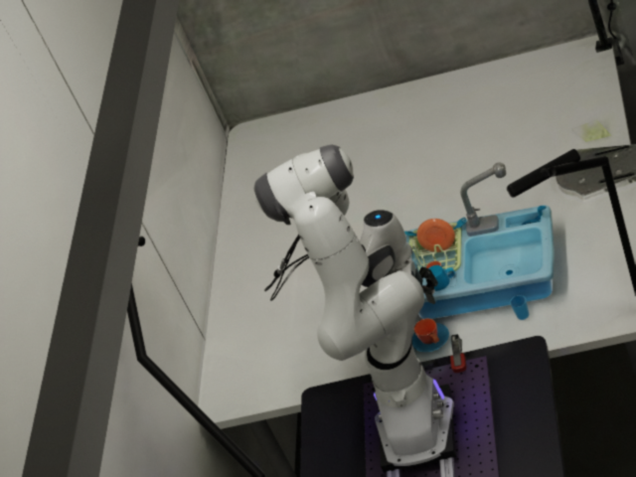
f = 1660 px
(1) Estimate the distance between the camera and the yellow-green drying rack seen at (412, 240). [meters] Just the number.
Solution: 4.34
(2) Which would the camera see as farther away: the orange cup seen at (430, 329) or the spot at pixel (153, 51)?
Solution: orange cup seen at (430, 329)
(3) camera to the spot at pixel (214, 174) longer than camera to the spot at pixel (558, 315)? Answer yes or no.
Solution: Yes.
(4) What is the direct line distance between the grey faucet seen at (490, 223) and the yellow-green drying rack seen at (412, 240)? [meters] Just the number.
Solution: 0.21
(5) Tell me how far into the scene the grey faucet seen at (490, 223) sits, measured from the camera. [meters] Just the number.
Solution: 4.28
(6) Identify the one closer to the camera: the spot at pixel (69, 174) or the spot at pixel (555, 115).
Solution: spot at pixel (69, 174)
